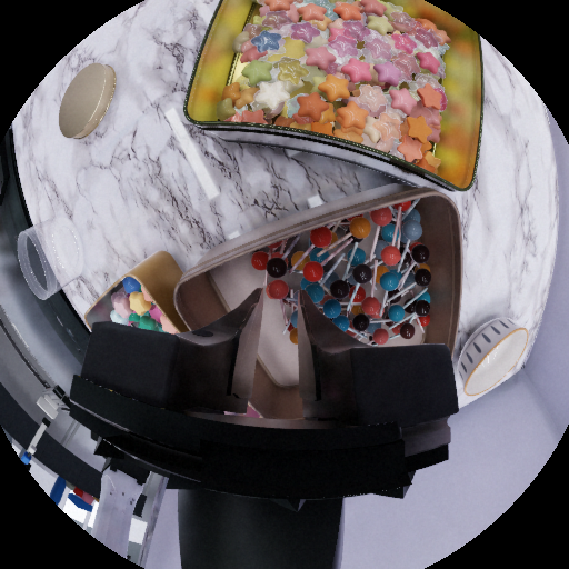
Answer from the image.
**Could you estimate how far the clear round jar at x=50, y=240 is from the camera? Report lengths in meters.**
0.123 m

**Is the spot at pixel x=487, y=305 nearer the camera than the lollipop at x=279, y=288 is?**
No

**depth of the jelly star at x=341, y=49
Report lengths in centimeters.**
7.6 cm

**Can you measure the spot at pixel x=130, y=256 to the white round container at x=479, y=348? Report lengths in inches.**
14.9 in

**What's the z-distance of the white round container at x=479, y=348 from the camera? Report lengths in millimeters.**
166 mm

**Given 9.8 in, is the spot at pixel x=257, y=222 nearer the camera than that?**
Yes

